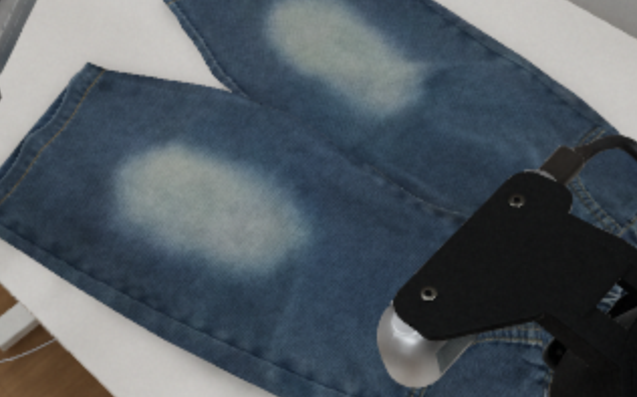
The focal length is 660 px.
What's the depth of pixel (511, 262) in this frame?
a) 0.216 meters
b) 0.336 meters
a) 0.216 meters
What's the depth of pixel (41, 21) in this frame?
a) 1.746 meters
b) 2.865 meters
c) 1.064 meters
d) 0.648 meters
d) 0.648 meters
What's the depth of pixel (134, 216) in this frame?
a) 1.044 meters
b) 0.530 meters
b) 0.530 meters
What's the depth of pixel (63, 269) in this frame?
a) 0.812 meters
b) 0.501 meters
b) 0.501 meters
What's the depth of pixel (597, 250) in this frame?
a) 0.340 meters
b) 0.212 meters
b) 0.212 meters
